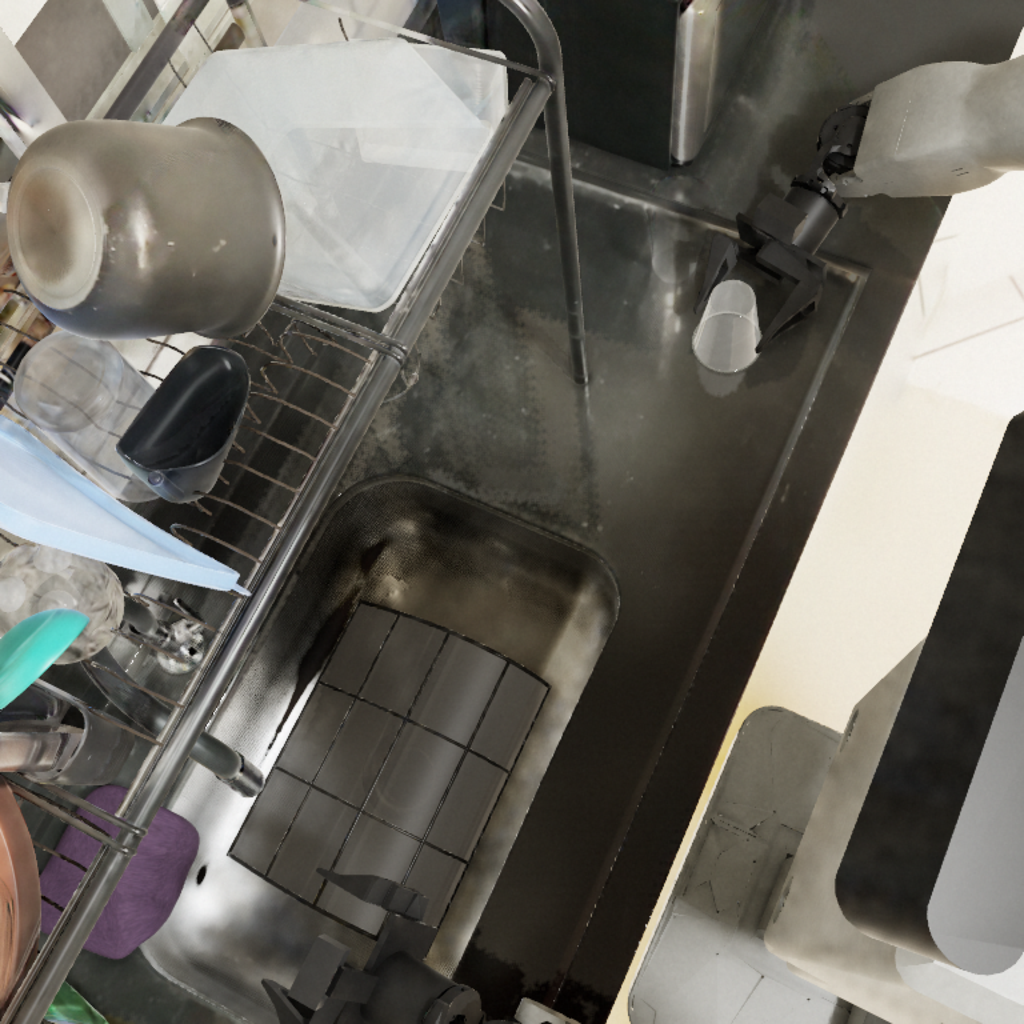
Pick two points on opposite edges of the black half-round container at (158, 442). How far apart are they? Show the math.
Actual size ~ 5.8 cm
Edges: (153, 392), (230, 446)
Size in the image = sqrt((230 - 153)**2 + (446 - 392)**2) = 94 px
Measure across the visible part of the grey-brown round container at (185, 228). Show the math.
Actual size ~ 15.3 cm
Edges: (7, 228), (286, 228)
Size in the image = 286 - 7 = 279 px
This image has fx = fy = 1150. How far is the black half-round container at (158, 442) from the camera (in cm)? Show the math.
Depth = focal length * actual size / size in the image = 1150 * 5.8 / 94 = 71.0 cm
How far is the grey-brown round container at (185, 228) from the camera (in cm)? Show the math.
Depth = focal length * actual size / size in the image = 1150 * 15.3 / 279 = 63.1 cm
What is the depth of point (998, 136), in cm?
96.4
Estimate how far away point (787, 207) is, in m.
1.061
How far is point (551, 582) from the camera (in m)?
1.249
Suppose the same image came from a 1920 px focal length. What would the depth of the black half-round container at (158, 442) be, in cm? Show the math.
Depth = focal length * actual size / size in the image = 1920 * 5.8 / 94 = 118.5 cm
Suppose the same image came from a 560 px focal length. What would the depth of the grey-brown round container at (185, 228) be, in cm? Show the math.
Depth = focal length * actual size / size in the image = 560 * 15.3 / 279 = 30.7 cm
